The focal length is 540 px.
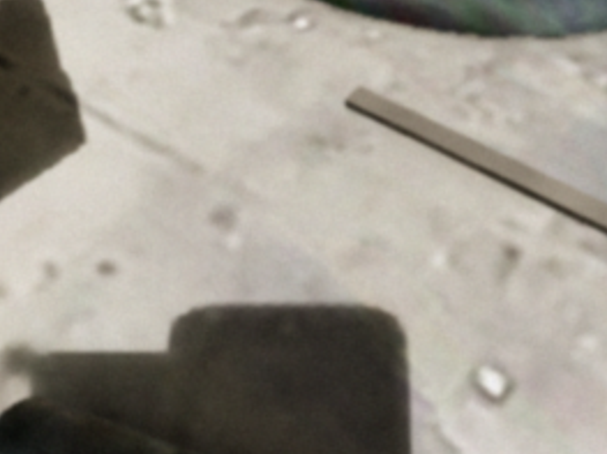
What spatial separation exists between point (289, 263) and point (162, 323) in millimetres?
28

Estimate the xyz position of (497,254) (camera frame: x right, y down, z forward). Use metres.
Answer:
(0.041, 0.007, 0.109)

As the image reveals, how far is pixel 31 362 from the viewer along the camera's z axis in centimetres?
10.3

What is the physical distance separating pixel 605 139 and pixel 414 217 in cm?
5.3

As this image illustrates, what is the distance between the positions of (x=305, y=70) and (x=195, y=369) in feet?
0.282

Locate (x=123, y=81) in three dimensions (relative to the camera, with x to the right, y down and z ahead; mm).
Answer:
(-44, -34, 152)

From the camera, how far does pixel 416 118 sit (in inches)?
5.20

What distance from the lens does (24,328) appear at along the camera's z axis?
0.353 feet

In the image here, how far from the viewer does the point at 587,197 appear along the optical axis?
11.3cm

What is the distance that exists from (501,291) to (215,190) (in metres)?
0.066

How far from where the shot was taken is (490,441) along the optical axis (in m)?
0.085

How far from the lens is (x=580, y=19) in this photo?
148 millimetres

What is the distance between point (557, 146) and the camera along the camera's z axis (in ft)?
0.416

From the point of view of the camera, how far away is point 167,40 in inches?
6.35

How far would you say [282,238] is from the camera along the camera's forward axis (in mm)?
116

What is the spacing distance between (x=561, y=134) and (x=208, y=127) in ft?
0.279

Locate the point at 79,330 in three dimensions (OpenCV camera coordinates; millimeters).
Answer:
(-42, 21, 106)

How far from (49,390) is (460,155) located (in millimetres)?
97
